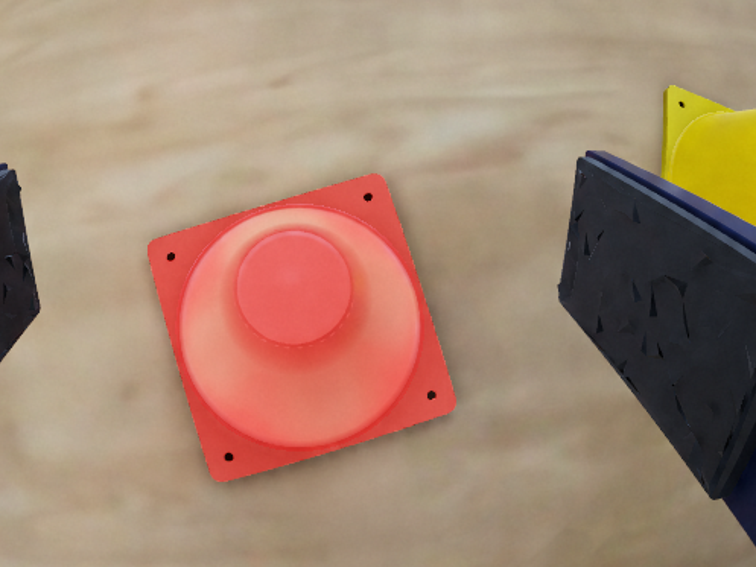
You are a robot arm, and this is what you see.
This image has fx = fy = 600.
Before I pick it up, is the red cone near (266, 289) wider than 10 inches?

No.

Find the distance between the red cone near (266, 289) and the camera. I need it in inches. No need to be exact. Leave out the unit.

5

